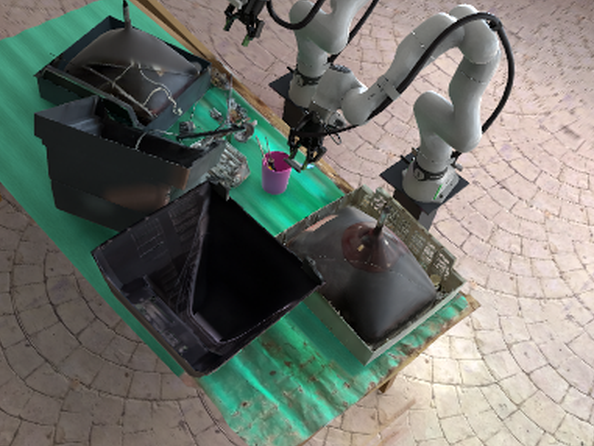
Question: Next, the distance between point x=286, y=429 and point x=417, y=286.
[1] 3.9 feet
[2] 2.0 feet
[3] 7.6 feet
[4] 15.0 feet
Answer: 2

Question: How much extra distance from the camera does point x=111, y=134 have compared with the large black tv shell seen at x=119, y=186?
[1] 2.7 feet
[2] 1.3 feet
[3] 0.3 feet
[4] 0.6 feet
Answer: 2

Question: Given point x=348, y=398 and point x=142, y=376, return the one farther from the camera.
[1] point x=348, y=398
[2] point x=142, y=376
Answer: 2

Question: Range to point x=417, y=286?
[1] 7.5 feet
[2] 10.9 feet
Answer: 1

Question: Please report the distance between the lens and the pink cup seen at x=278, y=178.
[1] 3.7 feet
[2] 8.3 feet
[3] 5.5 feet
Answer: 2

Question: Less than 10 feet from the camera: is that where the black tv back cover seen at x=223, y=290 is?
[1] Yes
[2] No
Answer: 1

